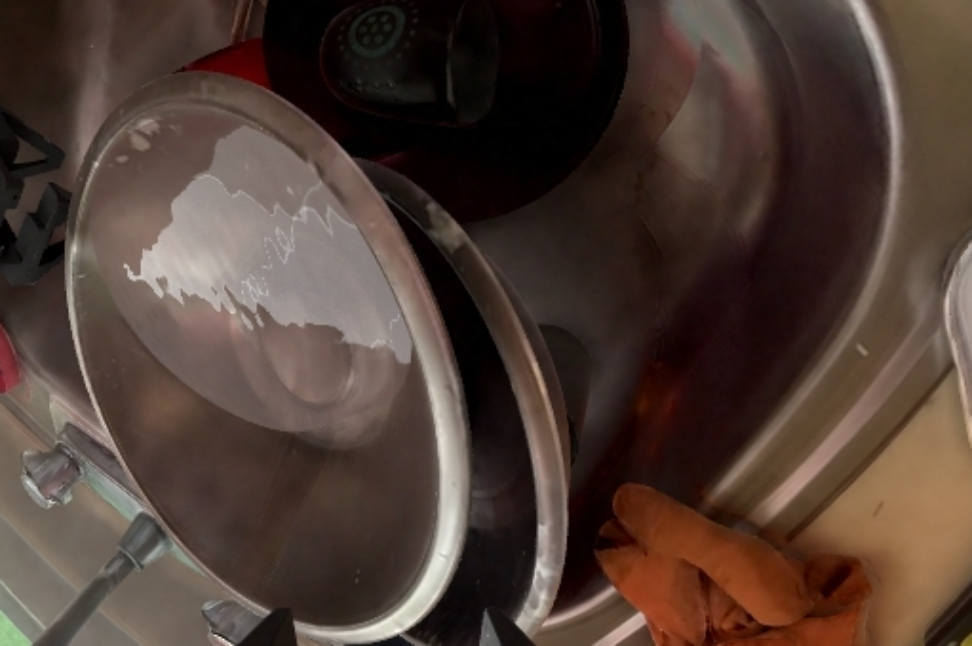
To bring the jaws onto the orange cloth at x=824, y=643 vertically in the wrist view, the gripper should travel 6.7 centimeters down.
To bring the jaws onto the dark printed cup at x=442, y=84 vertically in the wrist view, the gripper should travel 13.4 centimeters up.
To bring the jaws onto the knife vertically in the wrist view, the gripper should travel 7.1 centimeters down.
To bring the jaws onto the spot at x=727, y=225 vertically in the wrist view, the gripper should travel 8.0 centimeters up.
Measured left/right from the fingertips, the orange cloth sits 17.3 centimeters to the right.
